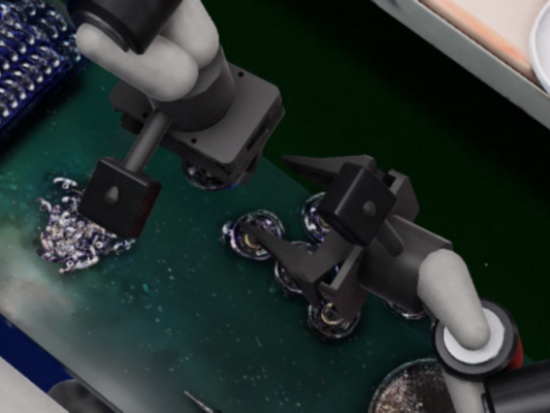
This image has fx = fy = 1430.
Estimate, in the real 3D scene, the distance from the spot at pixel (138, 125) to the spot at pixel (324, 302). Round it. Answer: Approx. 45 cm
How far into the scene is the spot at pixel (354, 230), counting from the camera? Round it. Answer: Approx. 94 cm
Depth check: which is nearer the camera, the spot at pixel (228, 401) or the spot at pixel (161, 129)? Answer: The spot at pixel (161, 129)
